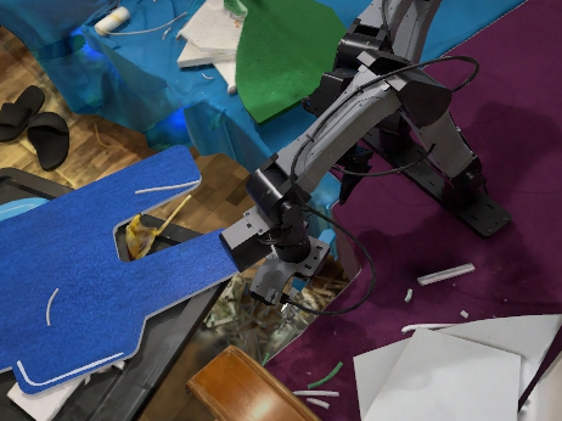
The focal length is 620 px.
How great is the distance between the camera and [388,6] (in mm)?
1017

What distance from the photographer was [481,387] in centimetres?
97.0

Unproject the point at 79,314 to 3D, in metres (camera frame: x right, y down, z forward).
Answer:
(-0.407, 0.211, 1.238)

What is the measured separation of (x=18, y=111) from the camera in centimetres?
230.0

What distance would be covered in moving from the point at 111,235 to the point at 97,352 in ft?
0.900

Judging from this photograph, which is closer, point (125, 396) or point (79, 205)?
point (125, 396)

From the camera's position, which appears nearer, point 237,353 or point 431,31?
point 237,353

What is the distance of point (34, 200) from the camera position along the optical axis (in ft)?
4.812

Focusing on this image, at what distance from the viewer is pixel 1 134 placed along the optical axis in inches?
90.03

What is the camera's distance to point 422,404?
0.959 meters

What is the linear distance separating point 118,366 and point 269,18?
0.916 metres

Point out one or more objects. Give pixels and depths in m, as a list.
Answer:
- white foam sheet (524, 336): 1.024 m
- white cylinder (108, 21): 1.736 m

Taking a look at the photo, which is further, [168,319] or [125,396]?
[168,319]

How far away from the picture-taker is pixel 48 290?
128.5 centimetres

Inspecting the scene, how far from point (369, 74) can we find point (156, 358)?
0.665 m

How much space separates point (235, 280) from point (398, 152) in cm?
67.8

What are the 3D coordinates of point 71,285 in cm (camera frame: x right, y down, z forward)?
(-44.1, 15.7, 128.4)

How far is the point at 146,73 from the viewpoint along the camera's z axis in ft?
5.409
